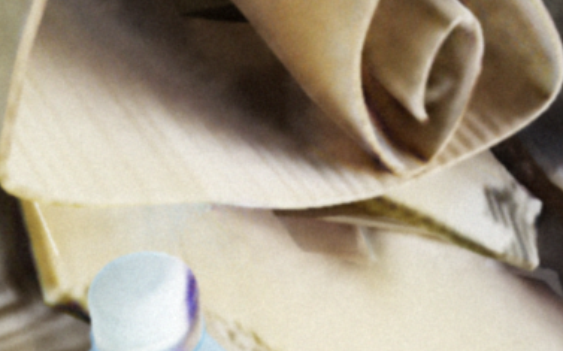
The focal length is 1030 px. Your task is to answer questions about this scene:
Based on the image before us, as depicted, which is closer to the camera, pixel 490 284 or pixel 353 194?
pixel 353 194

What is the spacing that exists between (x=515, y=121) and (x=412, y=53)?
69 millimetres

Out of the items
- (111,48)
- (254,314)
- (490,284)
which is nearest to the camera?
(111,48)

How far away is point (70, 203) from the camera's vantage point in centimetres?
26.8

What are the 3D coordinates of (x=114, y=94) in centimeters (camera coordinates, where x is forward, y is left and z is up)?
(32.2, 5.1, 2.5)

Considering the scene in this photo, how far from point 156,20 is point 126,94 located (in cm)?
6.3

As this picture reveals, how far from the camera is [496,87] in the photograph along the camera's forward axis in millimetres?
381

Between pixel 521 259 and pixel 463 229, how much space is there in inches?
1.22

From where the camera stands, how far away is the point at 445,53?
34.2 cm

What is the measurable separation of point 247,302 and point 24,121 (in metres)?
0.149

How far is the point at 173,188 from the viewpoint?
0.955 feet

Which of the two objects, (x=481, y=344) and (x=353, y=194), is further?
(x=481, y=344)

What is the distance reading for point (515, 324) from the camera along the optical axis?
0.488m

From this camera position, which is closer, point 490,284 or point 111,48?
point 111,48

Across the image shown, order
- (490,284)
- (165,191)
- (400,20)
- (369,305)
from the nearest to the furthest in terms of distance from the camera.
(165,191), (400,20), (369,305), (490,284)

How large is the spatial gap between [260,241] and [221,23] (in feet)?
0.320

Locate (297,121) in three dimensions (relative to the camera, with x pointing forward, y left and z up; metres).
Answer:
(0.370, -0.006, 0.019)

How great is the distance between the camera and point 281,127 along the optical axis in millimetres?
363

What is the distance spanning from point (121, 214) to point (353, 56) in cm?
15.5

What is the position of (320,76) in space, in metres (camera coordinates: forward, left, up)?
(0.327, -0.012, 0.031)

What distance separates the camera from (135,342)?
0.934ft

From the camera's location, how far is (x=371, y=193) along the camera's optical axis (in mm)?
345

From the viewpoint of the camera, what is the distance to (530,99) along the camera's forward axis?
1.222 feet
